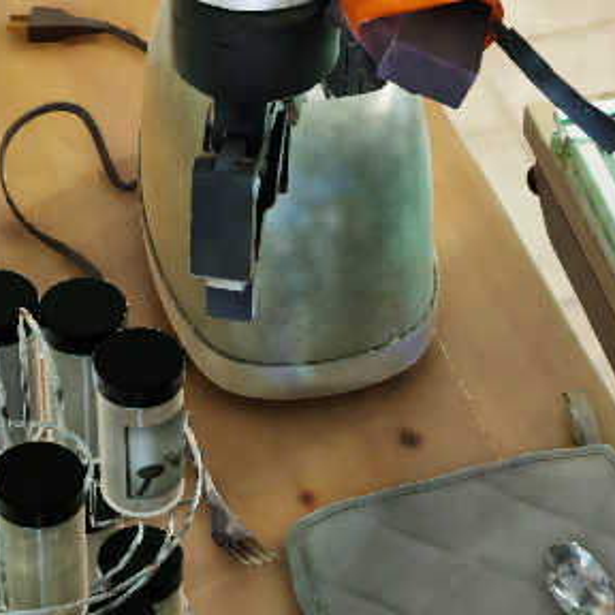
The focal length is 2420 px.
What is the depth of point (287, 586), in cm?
136.1
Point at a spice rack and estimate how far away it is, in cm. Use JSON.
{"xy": [199, 458], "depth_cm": 119.8}
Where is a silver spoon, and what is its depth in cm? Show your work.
Pixel: (579, 577)
Opposite edges: (553, 595), (604, 570)
Size in the image = √((604 - 553)² + (595 - 570)²) = 57 px
True size ≈ 3.3 cm
Depth = focal length × true size / size in the image = 2420 × 3.3 / 57 = 140.1 cm
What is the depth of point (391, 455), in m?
1.427
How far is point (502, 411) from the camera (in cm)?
144.7
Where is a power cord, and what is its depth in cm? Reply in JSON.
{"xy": [48, 240], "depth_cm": 156.5}
